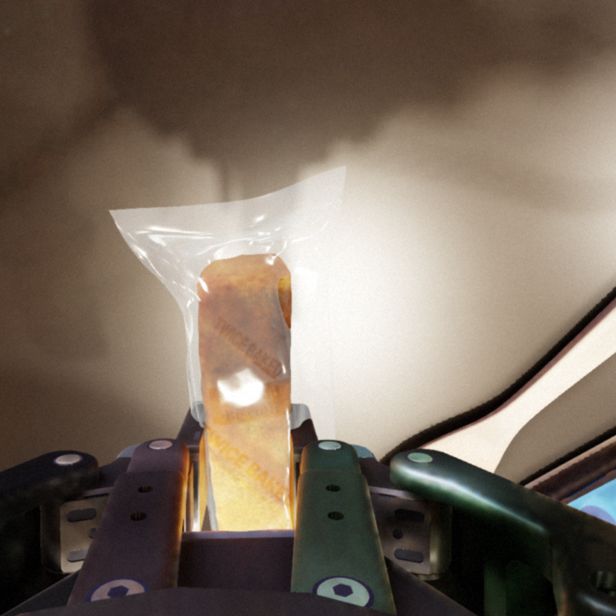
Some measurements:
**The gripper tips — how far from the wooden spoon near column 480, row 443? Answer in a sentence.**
Right now, the wooden spoon is 16.6 cm from the gripper tips.

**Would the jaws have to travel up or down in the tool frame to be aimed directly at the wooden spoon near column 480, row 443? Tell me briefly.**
Go down.

